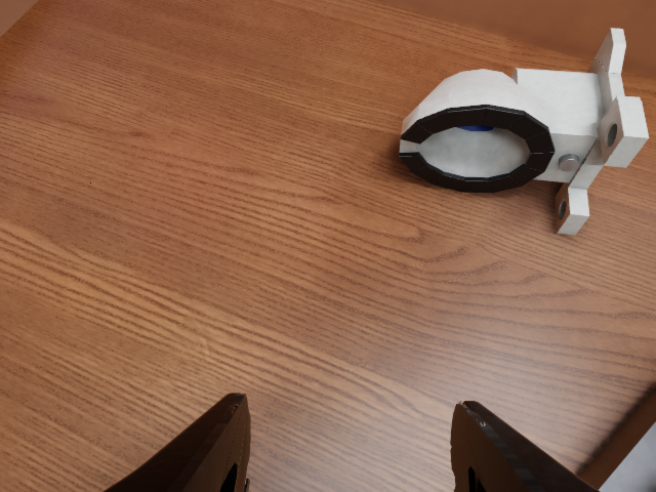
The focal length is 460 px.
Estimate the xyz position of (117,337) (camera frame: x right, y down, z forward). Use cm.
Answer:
(-15.2, 6.6, 33.0)

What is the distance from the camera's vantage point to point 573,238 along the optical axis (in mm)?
373

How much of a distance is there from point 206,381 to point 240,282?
76 mm

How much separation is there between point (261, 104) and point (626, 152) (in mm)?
296

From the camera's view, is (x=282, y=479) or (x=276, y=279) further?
(x=276, y=279)

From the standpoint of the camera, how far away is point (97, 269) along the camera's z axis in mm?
352

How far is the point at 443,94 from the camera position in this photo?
32.8 centimetres

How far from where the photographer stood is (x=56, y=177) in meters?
0.388

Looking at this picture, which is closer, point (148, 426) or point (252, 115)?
point (148, 426)

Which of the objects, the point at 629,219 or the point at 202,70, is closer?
the point at 629,219

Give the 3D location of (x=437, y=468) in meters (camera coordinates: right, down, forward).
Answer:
(0.071, 0.145, 0.297)

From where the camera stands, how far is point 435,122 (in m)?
0.326

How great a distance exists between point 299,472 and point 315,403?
4.3 centimetres

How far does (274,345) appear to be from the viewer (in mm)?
329

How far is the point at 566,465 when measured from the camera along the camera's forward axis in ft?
0.982

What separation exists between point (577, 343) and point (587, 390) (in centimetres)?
3.3

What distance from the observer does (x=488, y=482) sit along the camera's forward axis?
0.073m
